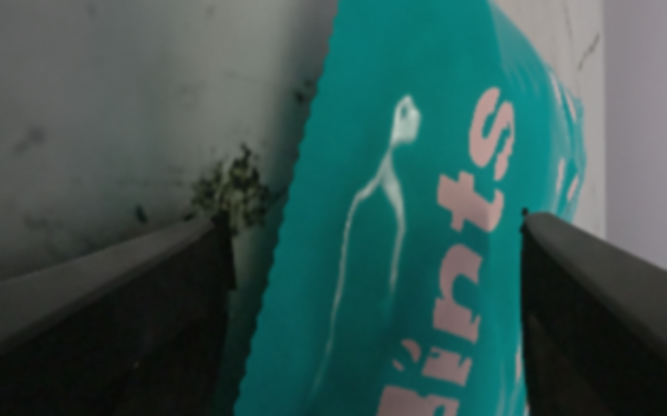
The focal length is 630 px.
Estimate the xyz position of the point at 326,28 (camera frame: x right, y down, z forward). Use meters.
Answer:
(-0.001, -0.036, 0.123)

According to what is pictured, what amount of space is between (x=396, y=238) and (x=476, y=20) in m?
0.041

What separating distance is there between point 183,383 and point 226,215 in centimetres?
2.4

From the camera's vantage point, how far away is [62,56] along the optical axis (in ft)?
0.256

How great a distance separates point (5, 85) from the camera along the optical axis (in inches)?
2.87

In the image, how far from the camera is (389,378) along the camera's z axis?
10.2cm

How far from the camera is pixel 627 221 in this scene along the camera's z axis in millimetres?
500

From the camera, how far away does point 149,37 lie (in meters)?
0.088

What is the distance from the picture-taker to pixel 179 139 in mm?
95

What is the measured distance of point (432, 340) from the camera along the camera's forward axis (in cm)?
10.3

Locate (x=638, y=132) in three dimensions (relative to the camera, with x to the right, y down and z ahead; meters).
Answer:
(0.236, -0.058, 0.455)

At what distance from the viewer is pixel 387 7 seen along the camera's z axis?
96 millimetres

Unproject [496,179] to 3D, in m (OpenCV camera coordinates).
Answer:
(0.029, -0.005, 0.109)

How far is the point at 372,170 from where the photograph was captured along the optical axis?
99 millimetres

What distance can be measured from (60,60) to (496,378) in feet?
0.305
